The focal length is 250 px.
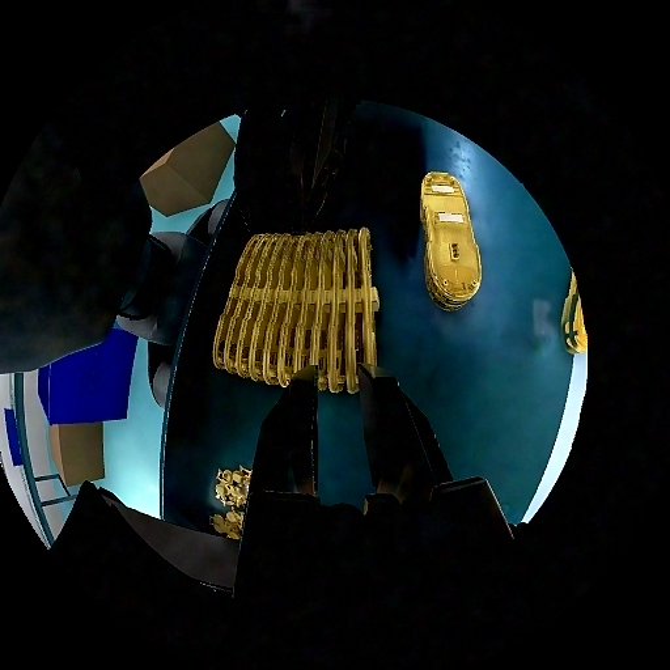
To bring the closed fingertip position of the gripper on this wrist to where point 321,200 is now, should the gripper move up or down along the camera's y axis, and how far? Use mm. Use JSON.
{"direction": "up", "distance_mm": 79}

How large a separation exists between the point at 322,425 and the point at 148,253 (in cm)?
22.6

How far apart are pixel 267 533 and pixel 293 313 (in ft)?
0.437

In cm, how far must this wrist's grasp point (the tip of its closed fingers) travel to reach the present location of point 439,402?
7.5

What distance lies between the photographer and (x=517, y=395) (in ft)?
0.420

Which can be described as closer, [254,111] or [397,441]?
[397,441]

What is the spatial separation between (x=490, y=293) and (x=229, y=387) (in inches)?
7.80

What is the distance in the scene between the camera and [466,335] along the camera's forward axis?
5.59 inches

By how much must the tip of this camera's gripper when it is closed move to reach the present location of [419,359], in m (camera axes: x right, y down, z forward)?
(0.050, -0.001, 0.038)

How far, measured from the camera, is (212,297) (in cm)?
18.8

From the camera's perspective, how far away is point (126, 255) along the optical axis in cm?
13.9

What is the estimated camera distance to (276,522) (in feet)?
0.074

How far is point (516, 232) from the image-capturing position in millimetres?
141

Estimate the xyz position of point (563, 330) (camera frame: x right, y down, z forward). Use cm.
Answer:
(16.0, -0.3, 12.1)

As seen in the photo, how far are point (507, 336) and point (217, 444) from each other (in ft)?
0.742

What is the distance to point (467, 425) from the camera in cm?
13.3

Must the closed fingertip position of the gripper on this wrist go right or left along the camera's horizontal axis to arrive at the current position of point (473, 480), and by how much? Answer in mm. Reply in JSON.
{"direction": "right", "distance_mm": 19}

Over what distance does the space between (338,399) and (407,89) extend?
15.5cm

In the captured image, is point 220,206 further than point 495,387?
Yes

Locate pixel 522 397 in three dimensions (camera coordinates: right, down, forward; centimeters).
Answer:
(12.4, 4.1, 12.7)

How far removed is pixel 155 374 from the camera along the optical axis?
0.253m

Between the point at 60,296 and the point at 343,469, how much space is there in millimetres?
218

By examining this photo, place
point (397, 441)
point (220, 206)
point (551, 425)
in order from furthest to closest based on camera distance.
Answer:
1. point (220, 206)
2. point (551, 425)
3. point (397, 441)

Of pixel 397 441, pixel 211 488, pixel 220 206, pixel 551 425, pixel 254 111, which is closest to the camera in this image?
pixel 397 441

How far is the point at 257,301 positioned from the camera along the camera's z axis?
147mm

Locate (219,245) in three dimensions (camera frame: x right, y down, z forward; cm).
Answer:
(-10.4, -8.1, 19.5)

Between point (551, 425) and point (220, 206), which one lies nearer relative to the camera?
point (551, 425)
